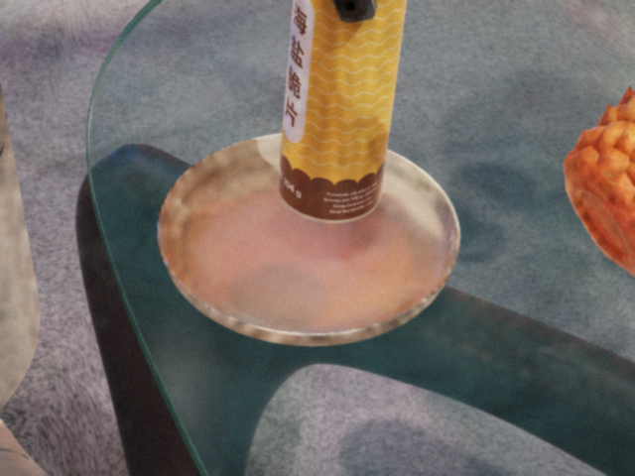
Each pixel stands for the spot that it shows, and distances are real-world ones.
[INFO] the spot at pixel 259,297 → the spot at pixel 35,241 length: 0.66 metres.
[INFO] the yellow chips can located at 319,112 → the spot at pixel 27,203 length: 0.77 metres.
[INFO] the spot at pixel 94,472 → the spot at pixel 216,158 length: 0.43 metres.
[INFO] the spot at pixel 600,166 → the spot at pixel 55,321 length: 0.88 metres.
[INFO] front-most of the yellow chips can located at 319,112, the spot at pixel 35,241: The yellow chips can located at 319,112.
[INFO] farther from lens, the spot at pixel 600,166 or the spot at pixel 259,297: The spot at pixel 259,297.
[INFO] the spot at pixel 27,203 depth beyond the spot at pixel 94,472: 0.26 metres.
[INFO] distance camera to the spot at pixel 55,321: 1.70 metres.
